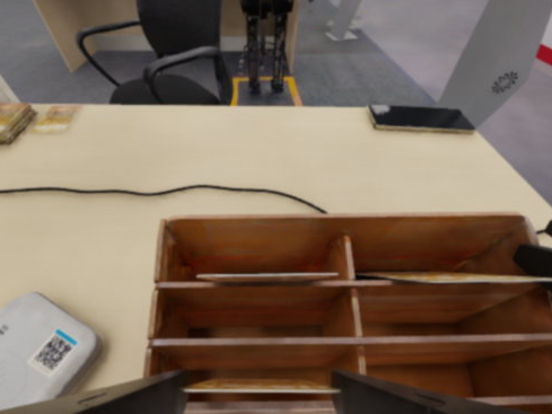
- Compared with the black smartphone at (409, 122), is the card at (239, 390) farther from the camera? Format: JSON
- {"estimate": false}
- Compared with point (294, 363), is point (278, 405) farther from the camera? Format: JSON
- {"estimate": false}
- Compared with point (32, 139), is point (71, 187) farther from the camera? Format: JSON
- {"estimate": false}
